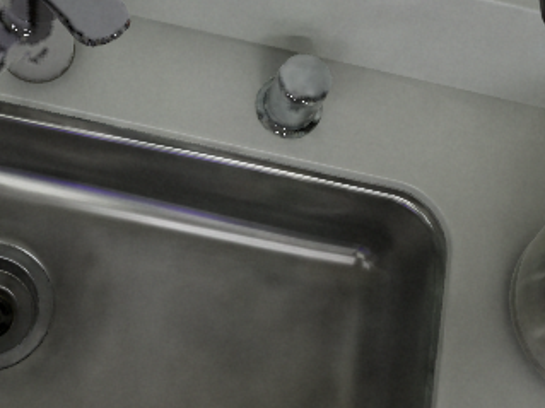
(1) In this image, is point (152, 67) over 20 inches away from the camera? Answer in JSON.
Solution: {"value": true}
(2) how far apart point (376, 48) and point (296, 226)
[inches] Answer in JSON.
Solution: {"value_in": 7.6}
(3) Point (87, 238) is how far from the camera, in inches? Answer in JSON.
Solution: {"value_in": 38.9}
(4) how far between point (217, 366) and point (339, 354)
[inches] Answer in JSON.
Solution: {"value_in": 4.4}
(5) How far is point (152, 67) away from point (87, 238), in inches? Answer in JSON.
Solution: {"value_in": 7.3}
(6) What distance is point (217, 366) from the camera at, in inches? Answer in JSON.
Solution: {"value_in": 38.6}
